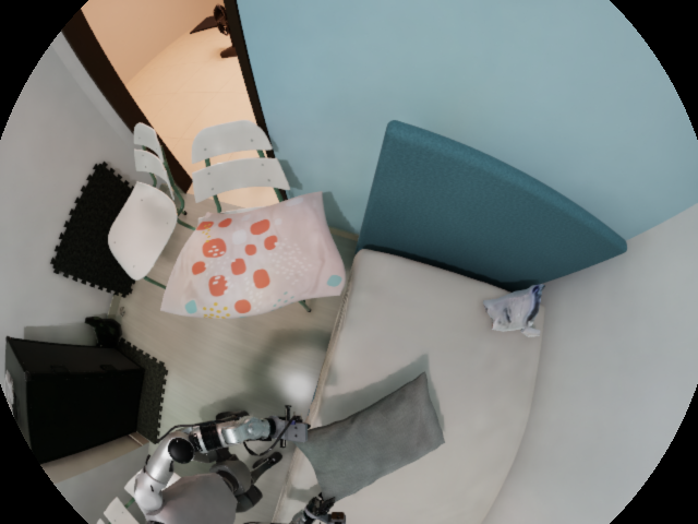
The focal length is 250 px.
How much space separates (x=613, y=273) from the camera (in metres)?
0.604

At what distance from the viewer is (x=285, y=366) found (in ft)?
3.943

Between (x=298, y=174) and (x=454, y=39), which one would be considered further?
(x=298, y=174)

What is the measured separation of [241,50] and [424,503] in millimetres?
1582

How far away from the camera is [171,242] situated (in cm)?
134.3

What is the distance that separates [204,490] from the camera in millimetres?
406

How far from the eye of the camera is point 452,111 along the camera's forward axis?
492 millimetres

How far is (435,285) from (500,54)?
790mm

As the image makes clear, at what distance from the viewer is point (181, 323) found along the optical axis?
1215 millimetres

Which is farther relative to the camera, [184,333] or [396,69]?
[184,333]

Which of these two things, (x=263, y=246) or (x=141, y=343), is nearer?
(x=263, y=246)

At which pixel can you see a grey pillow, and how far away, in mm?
(364, 456), 522 mm

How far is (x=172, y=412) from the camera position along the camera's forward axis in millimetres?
1058

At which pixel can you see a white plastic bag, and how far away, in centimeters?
(517, 313), 85.6 centimeters

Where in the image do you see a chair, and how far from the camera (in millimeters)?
[135, 233], 916 millimeters

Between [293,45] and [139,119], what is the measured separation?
1031 millimetres

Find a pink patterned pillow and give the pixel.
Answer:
(223, 246)

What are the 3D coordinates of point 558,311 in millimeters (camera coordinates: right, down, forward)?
(977, 231, 888)

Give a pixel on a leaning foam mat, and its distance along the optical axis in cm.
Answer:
[107, 199], 92.2 cm

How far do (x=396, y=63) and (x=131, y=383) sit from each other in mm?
1838

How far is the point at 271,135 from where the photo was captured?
0.758m

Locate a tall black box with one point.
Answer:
(97, 394)

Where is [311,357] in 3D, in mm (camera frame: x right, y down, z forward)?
(-191, 485, 1224)
